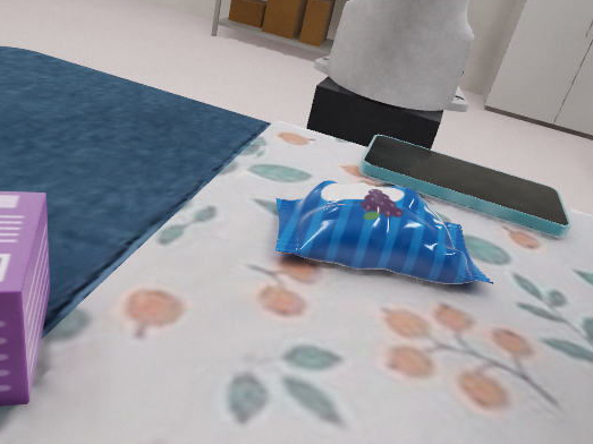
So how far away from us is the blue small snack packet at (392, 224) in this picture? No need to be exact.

29 centimetres

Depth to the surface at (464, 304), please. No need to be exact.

29 centimetres

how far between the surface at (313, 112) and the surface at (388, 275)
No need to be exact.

35 centimetres

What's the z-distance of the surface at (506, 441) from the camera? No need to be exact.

22 centimetres

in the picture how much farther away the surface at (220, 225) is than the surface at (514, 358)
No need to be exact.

4 centimetres

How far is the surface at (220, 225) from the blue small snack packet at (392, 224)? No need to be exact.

10 centimetres

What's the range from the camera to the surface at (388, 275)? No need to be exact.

30 centimetres

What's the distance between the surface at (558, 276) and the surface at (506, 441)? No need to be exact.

16 centimetres

